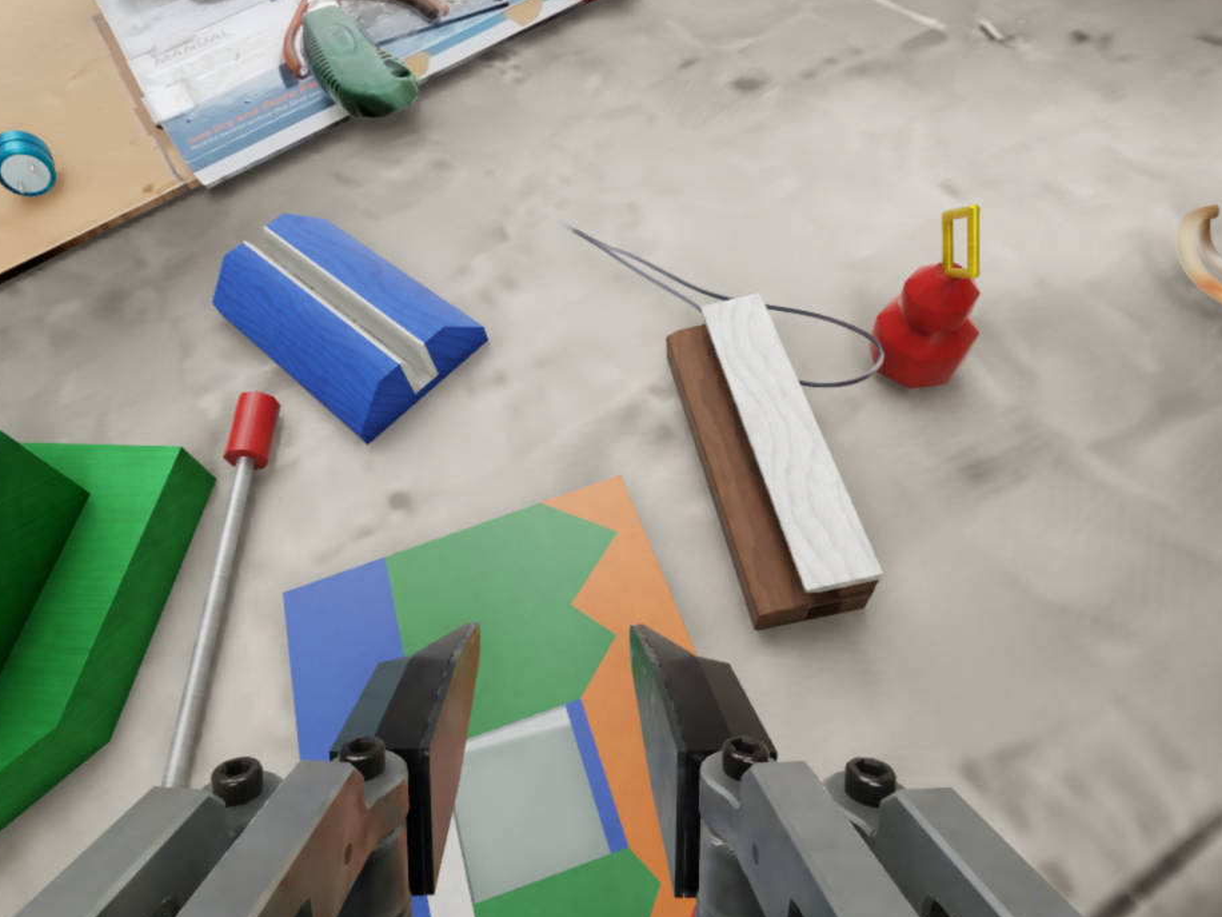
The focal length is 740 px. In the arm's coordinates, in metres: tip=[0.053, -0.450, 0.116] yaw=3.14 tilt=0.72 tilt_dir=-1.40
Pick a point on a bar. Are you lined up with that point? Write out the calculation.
Bar: at (742, 410)
Where the gripper would land, going straight down: (592, 714)
Error right in the image ~ 0.052 m
Error up in the image ~ 0.086 m
Image right, in the arm's axes = (cos(yaw), sin(yaw)) = (cos(3.14), sin(3.14)) = (-1.000, 0.002)
Image up, in the arm's axes = (-sin(yaw), cos(yaw)) = (-0.002, -1.000)
Move = error right * image right + error up * image up = 0.052 * (-1.000, 0.002) + 0.086 * (-0.002, -1.000) = (-0.052, -0.086) m
Target = tip + move = (0.053, -0.450) + (-0.052, -0.086) = (0.001, -0.536) m
Distance to move = sqrt((-0.052)**2 + (-0.086)**2) = 0.100 m
Lined up (within 0.02 m)? 0.100 >= 0.02, so no
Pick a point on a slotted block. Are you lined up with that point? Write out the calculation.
Slotted block: at (352, 299)
Where the gripper would land, going straight down: (592, 714)
Error right in the image ~ -0.089 m
Error up in the image ~ 0.157 m
Image right, in the arm's axes = (cos(yaw), sin(yaw)) = (cos(3.14), sin(3.14)) = (-1.000, 0.002)
Image up, in the arm's axes = (-sin(yaw), cos(yaw)) = (-0.002, -1.000)
Move = error right * image right + error up * image up = -0.089 * (-1.000, 0.002) + 0.157 * (-0.002, -1.000) = (0.089, -0.157) m
Target = tip + move = (0.053, -0.450) + (0.089, -0.157) = (0.142, -0.607) m
Distance to move = sqrt(0.089**2 + (-0.157)**2) = 0.180 m
Lined up (within 0.02 m)? 0.180 >= 0.02, so no
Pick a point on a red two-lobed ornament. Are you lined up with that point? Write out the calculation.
Red two-lobed ornament: at (933, 302)
Where the gripper would land, going straight down: (592, 714)
Error right in the image ~ 0.111 m
Error up in the image ~ 0.109 m
Image right, in the arm's axes = (cos(yaw), sin(yaw)) = (cos(3.14), sin(3.14)) = (-1.000, 0.002)
Image up, in the arm's axes = (-sin(yaw), cos(yaw)) = (-0.002, -1.000)
Move = error right * image right + error up * image up = 0.111 * (-1.000, 0.002) + 0.109 * (-0.002, -1.000) = (-0.111, -0.109) m
Target = tip + move = (0.053, -0.450) + (-0.111, -0.109) = (-0.058, -0.559) m
Distance to move = sqrt((-0.111)**2 + (-0.109)**2) = 0.156 m
Lined up (within 0.02 m)? 0.156 >= 0.02, so no
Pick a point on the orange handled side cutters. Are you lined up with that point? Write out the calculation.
Orange handled side cutters: at (431, 12)
Where the gripper would land, going straight down: (592, 714)
Error right in the image ~ -0.080 m
Error up in the image ~ 0.381 m
Image right, in the arm's axes = (cos(yaw), sin(yaw)) = (cos(3.14), sin(3.14)) = (-1.000, 0.002)
Image up, in the arm's axes = (-sin(yaw), cos(yaw)) = (-0.002, -1.000)
Move = error right * image right + error up * image up = -0.080 * (-1.000, 0.002) + 0.381 * (-0.002, -1.000) = (0.079, -0.381) m
Target = tip + move = (0.053, -0.450) + (0.079, -0.381) = (0.132, -0.831) m
Distance to move = sqrt(0.079**2 + (-0.381)**2) = 0.389 m
Lined up (within 0.02 m)? 0.389 >= 0.02, so no
